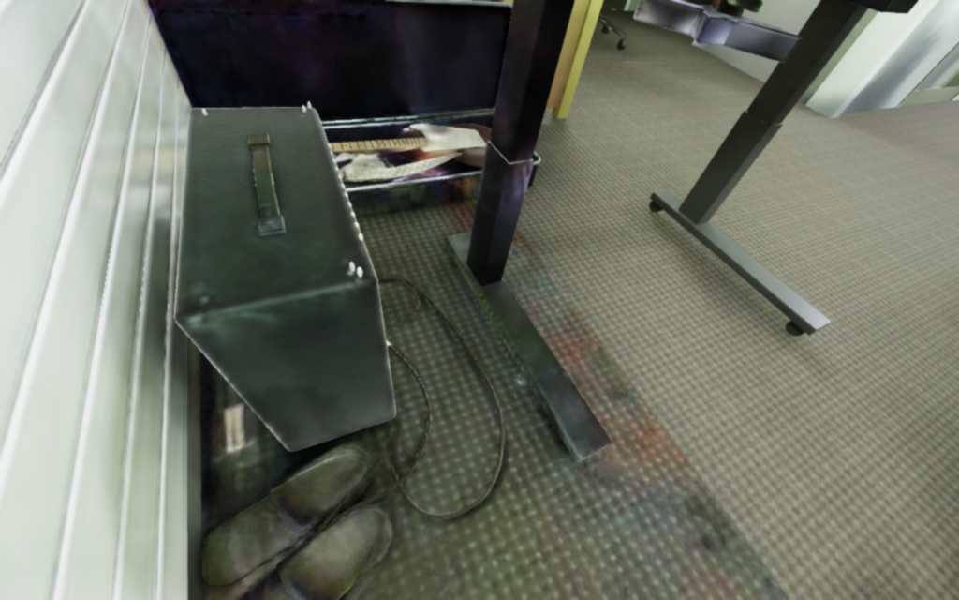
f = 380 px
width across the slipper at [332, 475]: 9.8 centimetres.
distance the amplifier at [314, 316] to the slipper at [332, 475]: 35.5 centimetres.
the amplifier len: 60.6 centimetres.
